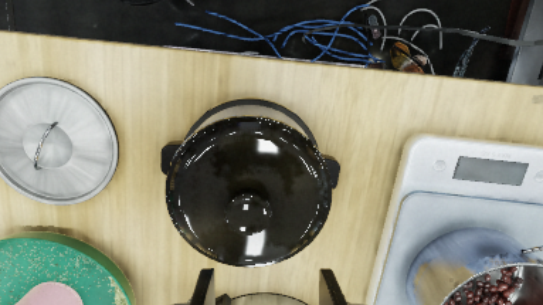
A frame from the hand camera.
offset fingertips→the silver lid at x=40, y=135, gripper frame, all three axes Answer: Left 20.0 cm, up 6.9 cm, forward 11.5 cm.
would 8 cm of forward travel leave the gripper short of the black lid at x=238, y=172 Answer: No.
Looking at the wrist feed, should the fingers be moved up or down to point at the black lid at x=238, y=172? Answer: Up.
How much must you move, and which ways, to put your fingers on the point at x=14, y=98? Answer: Left 21.7 cm, up 10.2 cm, forward 11.0 cm.
